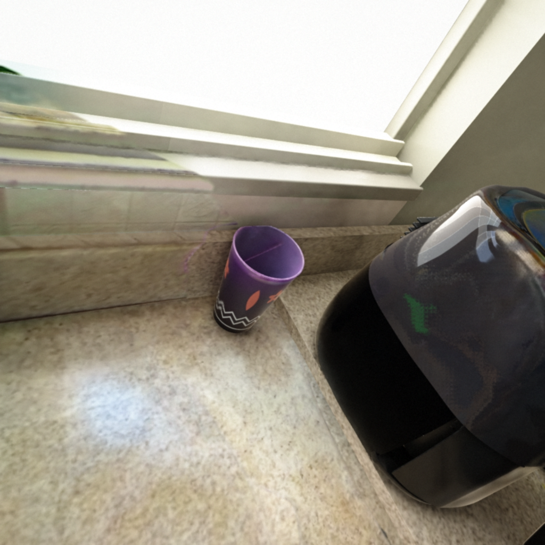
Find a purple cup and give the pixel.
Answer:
(255,253)

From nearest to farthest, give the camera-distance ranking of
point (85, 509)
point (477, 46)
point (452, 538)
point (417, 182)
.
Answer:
1. point (85, 509)
2. point (452, 538)
3. point (477, 46)
4. point (417, 182)

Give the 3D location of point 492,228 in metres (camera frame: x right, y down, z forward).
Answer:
(0.188, -0.038, 0.309)

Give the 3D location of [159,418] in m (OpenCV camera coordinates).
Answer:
(-0.122, 0.157, 0.388)

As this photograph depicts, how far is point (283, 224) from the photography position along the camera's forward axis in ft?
1.63

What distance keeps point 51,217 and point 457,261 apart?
1.233 feet

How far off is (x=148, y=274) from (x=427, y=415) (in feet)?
1.10

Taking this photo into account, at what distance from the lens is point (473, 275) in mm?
314

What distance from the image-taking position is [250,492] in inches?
14.76

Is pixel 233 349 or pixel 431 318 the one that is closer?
pixel 431 318

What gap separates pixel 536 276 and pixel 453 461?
0.19m

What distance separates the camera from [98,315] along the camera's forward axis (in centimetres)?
43.6

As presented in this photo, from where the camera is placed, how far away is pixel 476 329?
310mm

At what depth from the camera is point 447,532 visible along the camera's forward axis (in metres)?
0.41

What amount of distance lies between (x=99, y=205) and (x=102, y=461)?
24.5 centimetres

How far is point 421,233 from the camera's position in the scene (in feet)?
1.24

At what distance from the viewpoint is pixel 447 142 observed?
0.53 meters

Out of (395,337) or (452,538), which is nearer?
(395,337)
